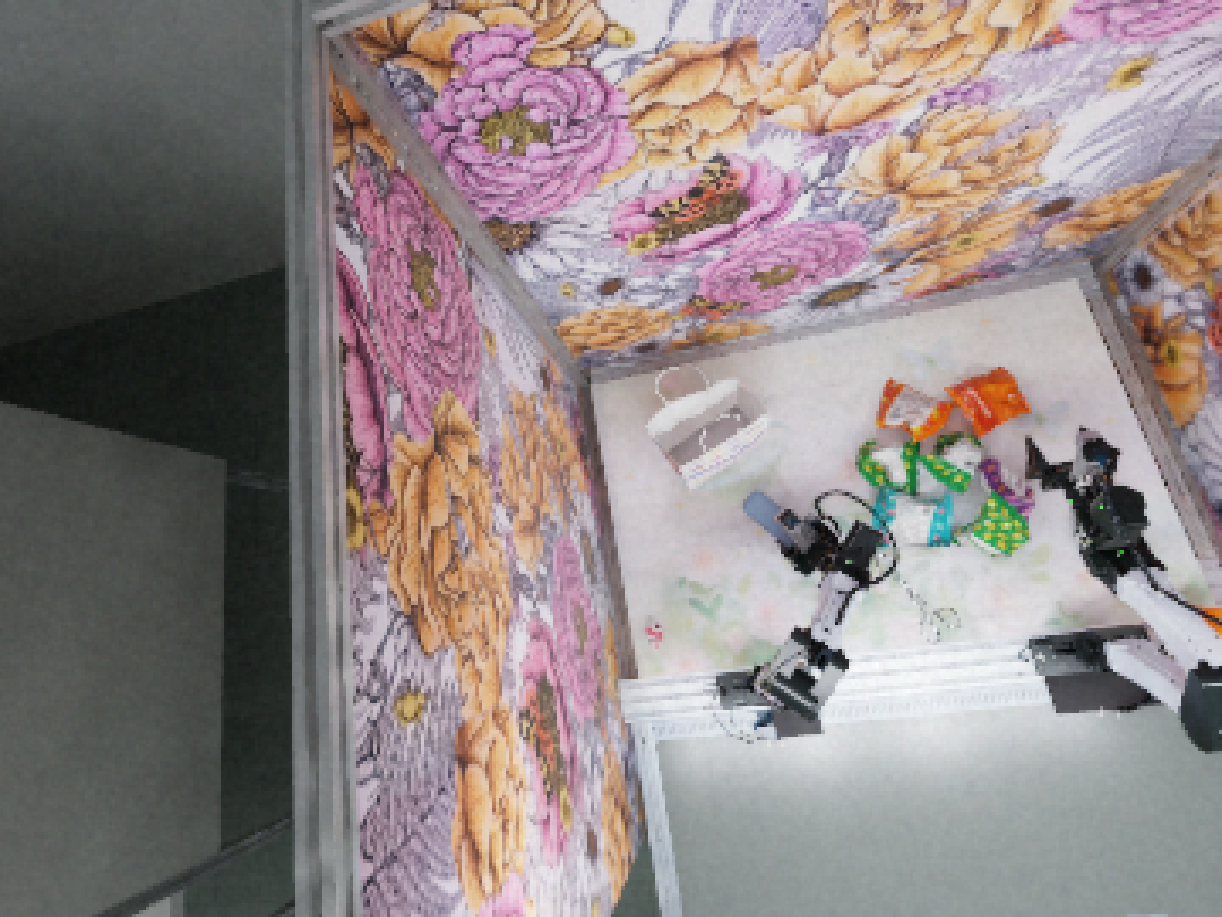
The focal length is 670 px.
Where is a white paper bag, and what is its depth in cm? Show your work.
Position in the image: (697, 446)
Endpoints: (661, 449), (749, 391)
Size in the image = √((749 − 661)² + (449 − 391)²) = 105 px
Actual size ≈ 24.3 cm
Distance from the camera = focal length × actual size / size in the image = 670 × 24.3 / 105 = 155.1 cm
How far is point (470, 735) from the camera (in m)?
0.70
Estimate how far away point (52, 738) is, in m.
1.40
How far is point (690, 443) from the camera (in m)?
1.59
